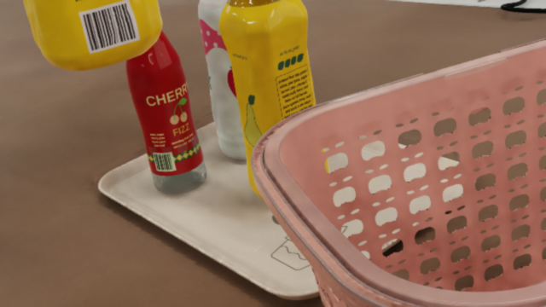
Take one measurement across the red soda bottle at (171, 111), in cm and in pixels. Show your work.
Physical span ≈ 4.7 cm
Endpoints: (139, 120), (190, 107)
Apparent span = √((190 - 139)² + (120 - 107)²) = 53 px
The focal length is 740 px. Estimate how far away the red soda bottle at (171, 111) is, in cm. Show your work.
Distance = focal length × physical span / apparent span = 740 × 4.7 / 53 = 65.6 cm
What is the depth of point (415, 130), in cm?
72.9
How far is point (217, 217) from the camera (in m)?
0.63
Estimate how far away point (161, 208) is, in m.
0.66
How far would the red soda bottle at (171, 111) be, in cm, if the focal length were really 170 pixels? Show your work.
Distance = focal length × physical span / apparent span = 170 × 4.7 / 53 = 15.1 cm
